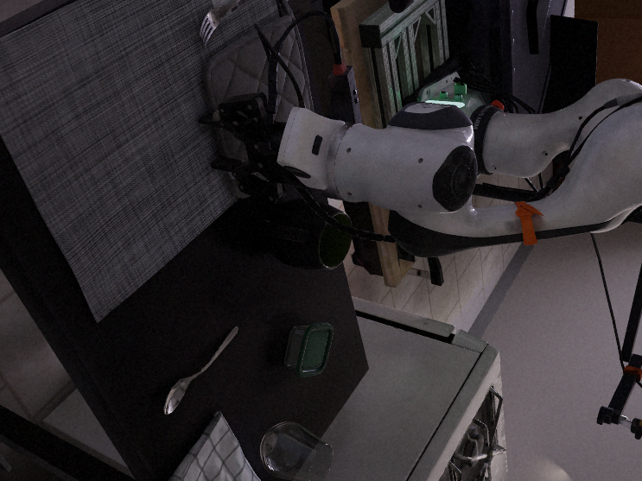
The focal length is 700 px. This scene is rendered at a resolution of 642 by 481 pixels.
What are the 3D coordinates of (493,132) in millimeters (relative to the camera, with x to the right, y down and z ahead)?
(300, -188, 1214)

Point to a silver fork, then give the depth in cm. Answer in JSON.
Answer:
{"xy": [214, 19], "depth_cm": 87.2}

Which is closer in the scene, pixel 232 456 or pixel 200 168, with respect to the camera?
pixel 200 168

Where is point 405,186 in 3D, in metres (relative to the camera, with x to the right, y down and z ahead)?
(0.086, -0.054, 0.709)

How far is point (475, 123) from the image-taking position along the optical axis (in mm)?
1230

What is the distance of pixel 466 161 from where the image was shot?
713mm

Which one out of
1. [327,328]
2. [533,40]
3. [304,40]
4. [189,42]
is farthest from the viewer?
[304,40]

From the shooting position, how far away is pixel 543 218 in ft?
2.637

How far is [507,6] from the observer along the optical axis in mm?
1310

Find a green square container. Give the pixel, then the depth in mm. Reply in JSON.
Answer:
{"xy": [308, 358], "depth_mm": 1159}

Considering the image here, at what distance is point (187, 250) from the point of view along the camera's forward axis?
0.920 metres

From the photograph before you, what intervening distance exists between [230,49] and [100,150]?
22.7 cm

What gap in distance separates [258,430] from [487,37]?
0.901m

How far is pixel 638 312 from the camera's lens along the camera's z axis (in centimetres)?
145.8

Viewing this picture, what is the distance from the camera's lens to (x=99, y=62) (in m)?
0.749

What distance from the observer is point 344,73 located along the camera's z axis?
82.0 centimetres

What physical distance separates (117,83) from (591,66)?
3.640 feet

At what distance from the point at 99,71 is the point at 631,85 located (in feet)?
2.698

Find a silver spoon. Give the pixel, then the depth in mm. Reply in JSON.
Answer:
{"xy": [170, 407], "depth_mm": 940}

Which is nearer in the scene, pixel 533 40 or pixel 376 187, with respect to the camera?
pixel 376 187

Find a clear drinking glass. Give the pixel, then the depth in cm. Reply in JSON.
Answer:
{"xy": [293, 448], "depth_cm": 110.3}
